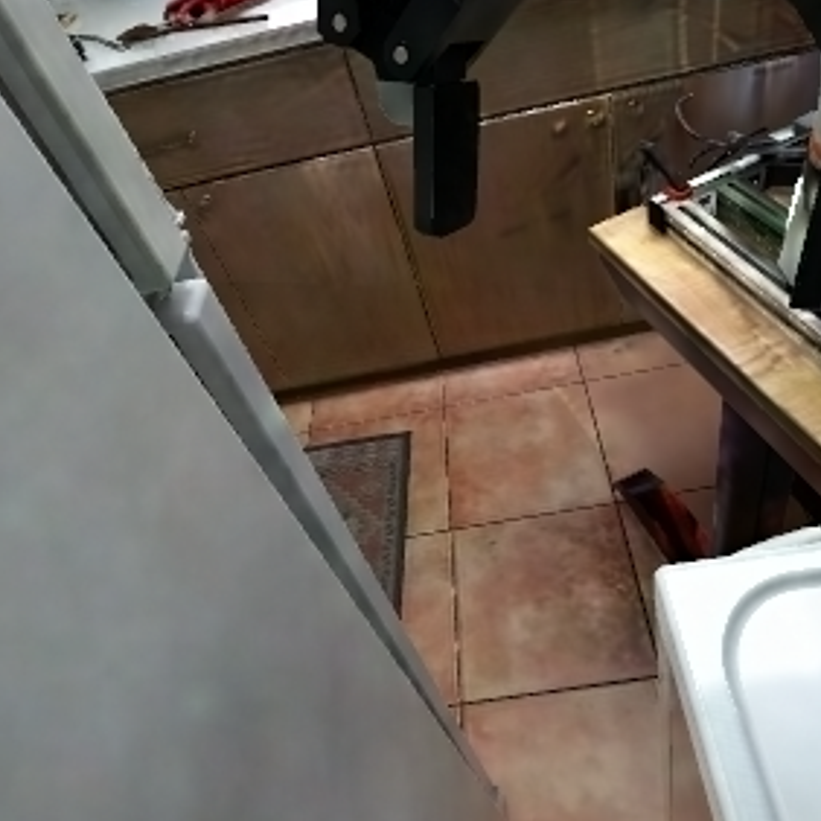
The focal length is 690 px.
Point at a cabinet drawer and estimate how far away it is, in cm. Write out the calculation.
Position in the image: (280, 97)
Endpoints: (226, 67), (250, 168)
Size in the image = √((250 − 226)² + (168 − 67)²) = 104 px
True size ≈ 19.2 cm
Distance from the camera = focal length × true size ÷ size in the image = 690 × 19.2 ÷ 104 = 127.4 cm
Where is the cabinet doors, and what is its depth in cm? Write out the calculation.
Position in the image: (324, 321)
Endpoints: (238, 296), (404, 244)
Size in the image = √((404 − 238)² + (296 − 244)²) = 174 px
True size ≈ 40.3 cm
Distance from the camera = focal length × true size ÷ size in the image = 690 × 40.3 ÷ 174 = 159.8 cm
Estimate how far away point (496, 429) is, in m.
1.640
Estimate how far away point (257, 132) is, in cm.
131.9
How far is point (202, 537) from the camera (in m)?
0.330
